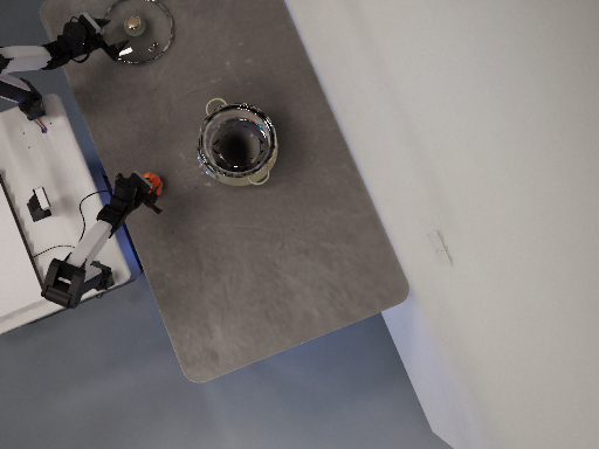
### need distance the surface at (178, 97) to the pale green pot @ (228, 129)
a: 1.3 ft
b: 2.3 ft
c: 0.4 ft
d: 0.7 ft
d

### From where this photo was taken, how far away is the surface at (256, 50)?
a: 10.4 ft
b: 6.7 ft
b

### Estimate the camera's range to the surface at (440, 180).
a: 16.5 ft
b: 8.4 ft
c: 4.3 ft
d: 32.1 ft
c

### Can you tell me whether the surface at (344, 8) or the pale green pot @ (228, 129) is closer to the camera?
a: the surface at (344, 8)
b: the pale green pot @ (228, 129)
a

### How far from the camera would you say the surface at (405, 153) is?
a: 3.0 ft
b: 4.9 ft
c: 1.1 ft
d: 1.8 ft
b

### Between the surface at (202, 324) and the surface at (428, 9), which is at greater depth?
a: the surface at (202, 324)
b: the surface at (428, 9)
a

